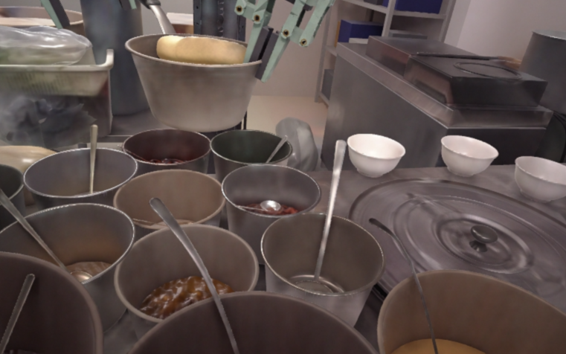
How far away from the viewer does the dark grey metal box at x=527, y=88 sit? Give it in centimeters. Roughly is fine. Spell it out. one hundred twenty-nine centimetres
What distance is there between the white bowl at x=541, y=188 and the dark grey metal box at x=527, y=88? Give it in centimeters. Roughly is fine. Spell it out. seventy-five centimetres
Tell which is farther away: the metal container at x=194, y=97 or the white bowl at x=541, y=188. the white bowl
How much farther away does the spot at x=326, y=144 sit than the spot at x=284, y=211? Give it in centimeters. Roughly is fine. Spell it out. one hundred eighty centimetres
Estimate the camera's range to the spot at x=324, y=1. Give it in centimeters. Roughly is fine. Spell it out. thirty-five centimetres
